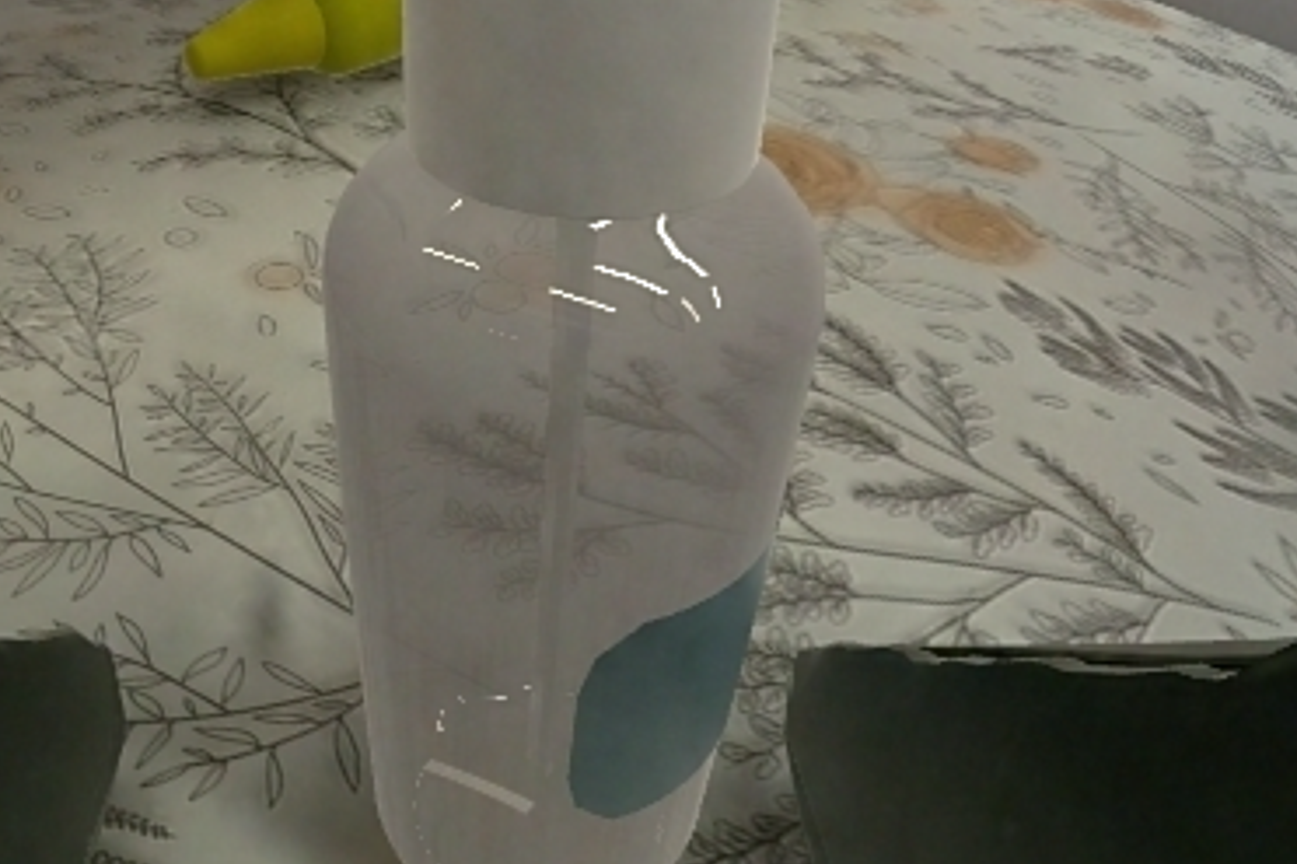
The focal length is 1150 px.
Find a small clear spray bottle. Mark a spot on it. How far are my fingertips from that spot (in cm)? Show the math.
Where the fingertips would meet: at (459, 589), depth ≈ 10.0 cm
Small clear spray bottle: at (536, 515), depth ≈ 6.4 cm
Ahead = object depth − fingertip depth = 6.4 − 10.0 = -3.6 cm
Right of the fingertips ≈ 0.5 cm
Down from the fingertips ≈ -0.9 cm
Distance = √(ahead² + right² + down²) = √((-3.6)² + 0.5² + (-0.9)²) = 3.7 cm
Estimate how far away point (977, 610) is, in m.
0.13
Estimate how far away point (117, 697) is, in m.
0.10
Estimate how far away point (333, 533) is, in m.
0.14
